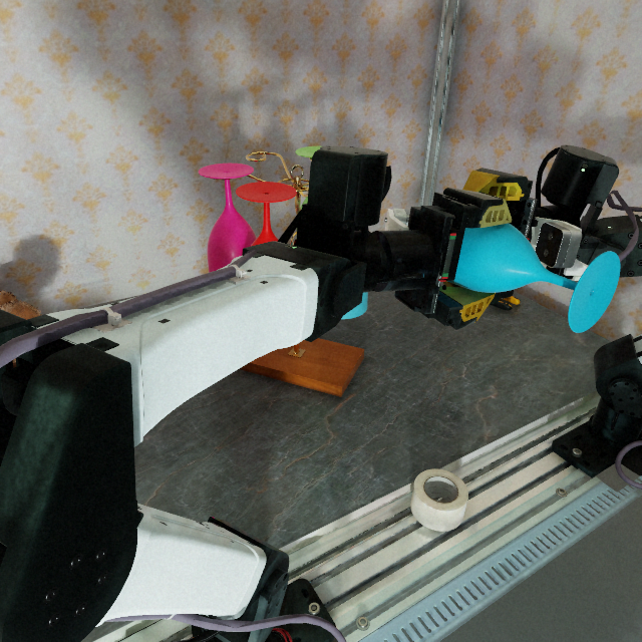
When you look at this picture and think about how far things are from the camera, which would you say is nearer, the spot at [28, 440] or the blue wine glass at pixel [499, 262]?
The spot at [28, 440] is nearer the lens.
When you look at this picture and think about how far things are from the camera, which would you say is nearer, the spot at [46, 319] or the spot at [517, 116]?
The spot at [46, 319] is nearer the lens.
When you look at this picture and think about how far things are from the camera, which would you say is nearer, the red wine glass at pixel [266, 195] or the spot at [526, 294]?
The red wine glass at pixel [266, 195] is nearer the lens.
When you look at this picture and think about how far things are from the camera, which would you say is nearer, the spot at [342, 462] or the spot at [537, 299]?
The spot at [342, 462] is nearer the lens.
